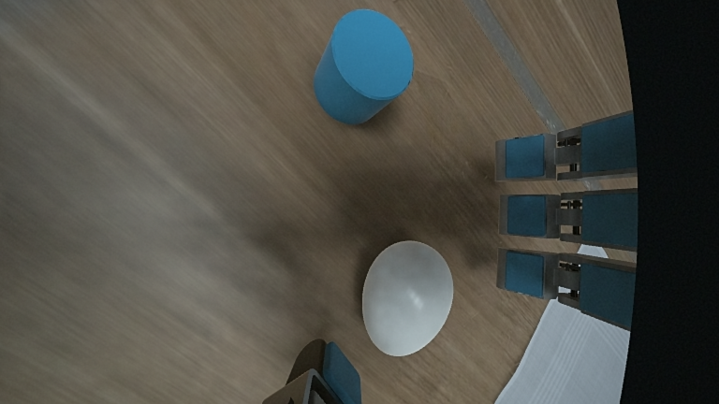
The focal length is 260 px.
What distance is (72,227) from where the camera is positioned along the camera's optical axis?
108 millimetres

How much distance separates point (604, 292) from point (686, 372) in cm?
13.4

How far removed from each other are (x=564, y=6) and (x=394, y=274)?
31.0 cm

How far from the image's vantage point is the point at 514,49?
0.218 m

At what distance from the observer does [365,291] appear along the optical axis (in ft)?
0.444

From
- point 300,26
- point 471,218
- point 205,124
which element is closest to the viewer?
point 205,124

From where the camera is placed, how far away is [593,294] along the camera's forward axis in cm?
11.8

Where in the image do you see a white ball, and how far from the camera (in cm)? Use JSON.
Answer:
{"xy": [403, 314], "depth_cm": 11.9}

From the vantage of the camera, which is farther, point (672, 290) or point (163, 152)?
point (163, 152)

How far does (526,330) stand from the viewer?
21.1 cm

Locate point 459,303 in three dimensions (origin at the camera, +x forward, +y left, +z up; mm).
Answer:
(185, -71, -73)

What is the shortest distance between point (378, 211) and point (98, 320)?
5.57 inches

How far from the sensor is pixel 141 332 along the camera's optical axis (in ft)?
0.380

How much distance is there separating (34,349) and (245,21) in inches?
6.78

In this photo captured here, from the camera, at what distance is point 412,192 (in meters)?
0.174

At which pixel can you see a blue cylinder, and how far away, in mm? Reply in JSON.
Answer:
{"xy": [353, 79], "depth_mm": 117}

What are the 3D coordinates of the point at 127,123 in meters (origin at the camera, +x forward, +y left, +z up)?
(0.117, 0.104, 0.035)

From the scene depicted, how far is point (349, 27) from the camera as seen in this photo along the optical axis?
117 millimetres
